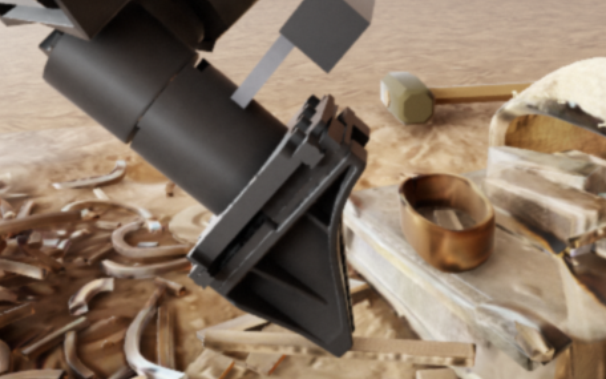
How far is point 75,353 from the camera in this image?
1.471 feet

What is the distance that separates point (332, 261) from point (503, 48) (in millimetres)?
1160

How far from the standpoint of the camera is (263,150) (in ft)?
0.938

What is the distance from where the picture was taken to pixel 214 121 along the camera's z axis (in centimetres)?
28.1

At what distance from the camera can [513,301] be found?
1.186ft

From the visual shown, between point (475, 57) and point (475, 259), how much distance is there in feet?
3.099

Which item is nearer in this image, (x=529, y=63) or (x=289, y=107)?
(x=289, y=107)

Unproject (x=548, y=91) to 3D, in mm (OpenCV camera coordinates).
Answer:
(207, -83, 527)

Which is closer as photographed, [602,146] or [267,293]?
[267,293]

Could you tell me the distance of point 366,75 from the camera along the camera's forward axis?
118.2cm

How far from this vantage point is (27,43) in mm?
1716

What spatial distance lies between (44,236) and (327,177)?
1.454 feet

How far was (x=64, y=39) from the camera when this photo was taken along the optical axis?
269mm

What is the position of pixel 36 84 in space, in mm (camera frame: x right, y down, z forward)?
(-537, -212, 1255)

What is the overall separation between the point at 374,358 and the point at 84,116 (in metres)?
0.824

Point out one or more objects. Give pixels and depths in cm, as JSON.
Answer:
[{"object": "flat brown strip", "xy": [360, 349], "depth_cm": 33.9}, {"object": "oval brown metal ring", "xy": [439, 254], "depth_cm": 40.9}]

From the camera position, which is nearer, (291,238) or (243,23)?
(291,238)

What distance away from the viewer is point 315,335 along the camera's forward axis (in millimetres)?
332
